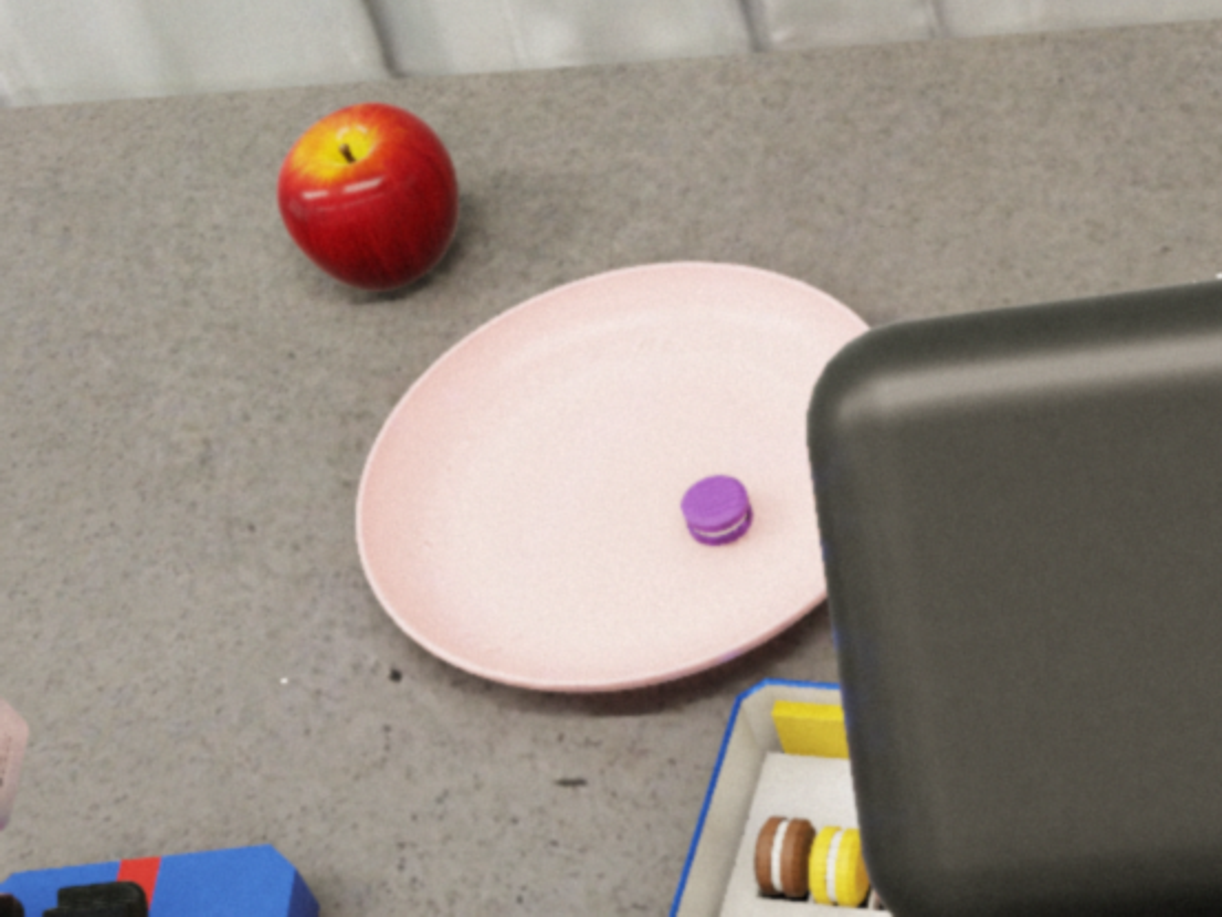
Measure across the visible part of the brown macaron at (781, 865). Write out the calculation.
Real size: about 2.6 cm
Edges: (777, 894), (789, 822)
Size in pixels = sqrt((789 - 777)^2 + (894 - 822)^2) = 73 px
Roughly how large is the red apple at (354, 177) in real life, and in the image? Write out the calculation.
Real size: about 8.7 cm
Edges: (307, 130), (439, 262)
Size in pixels = sqrt((439 - 307)^2 + (262 - 130)^2) = 187 px
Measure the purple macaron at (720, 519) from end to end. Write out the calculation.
Real size: about 3.0 cm
Edges: (706, 477), (728, 543)
Size in pixels = sqrt((728 - 706)^2 + (543 - 477)^2) = 70 px
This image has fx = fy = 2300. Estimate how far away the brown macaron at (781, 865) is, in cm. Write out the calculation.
Depth = focal length * real size / size in pixels = 2300 * 2.6 / 73 = 81.9 cm
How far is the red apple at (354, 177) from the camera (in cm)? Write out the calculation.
Depth = focal length * real size / size in pixels = 2300 * 8.7 / 187 = 107.0 cm
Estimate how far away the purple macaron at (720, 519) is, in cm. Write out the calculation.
Depth = focal length * real size / size in pixels = 2300 * 3.0 / 70 = 98.6 cm
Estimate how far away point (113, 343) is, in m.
1.118
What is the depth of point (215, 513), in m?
1.025
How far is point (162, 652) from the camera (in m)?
0.973
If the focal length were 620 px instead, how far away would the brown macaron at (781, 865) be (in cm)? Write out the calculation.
Depth = focal length * real size / size in pixels = 620 * 2.6 / 73 = 22.1 cm
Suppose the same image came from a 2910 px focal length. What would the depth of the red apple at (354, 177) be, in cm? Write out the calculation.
Depth = focal length * real size / size in pixels = 2910 * 8.7 / 187 = 135.4 cm
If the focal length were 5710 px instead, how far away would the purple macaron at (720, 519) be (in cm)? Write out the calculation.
Depth = focal length * real size / size in pixels = 5710 * 3.0 / 70 = 244.7 cm
